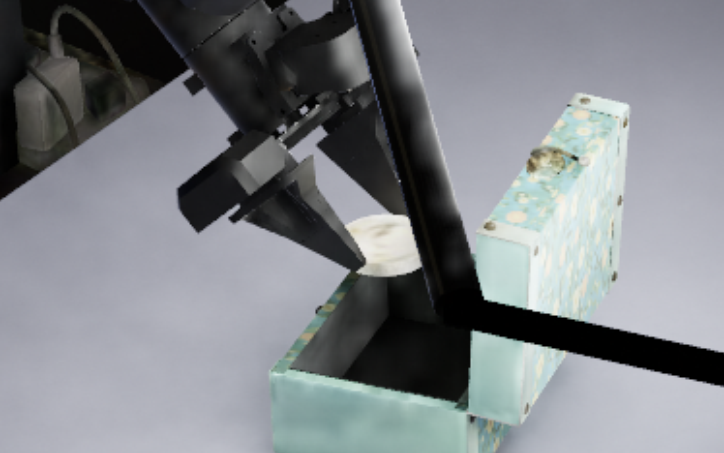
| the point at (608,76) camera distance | 2.74 m. |
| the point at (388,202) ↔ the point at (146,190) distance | 0.28 m. |
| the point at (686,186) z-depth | 2.61 m. |
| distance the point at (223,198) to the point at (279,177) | 0.04 m. |
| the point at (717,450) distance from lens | 2.36 m. |
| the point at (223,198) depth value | 2.30 m. |
